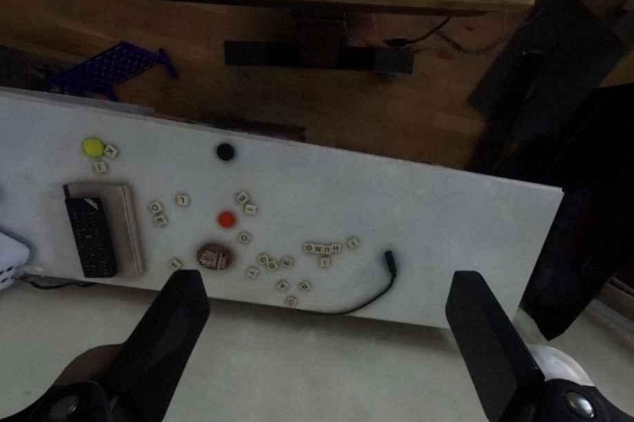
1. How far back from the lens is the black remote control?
Roughly 55.5 cm from the viewpoint.
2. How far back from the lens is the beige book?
Roughly 57.1 cm from the viewpoint.
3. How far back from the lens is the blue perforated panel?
Roughly 85.1 cm from the viewpoint.
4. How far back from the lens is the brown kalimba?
Roughly 59.9 cm from the viewpoint.
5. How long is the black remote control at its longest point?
16.2 cm, roughly.
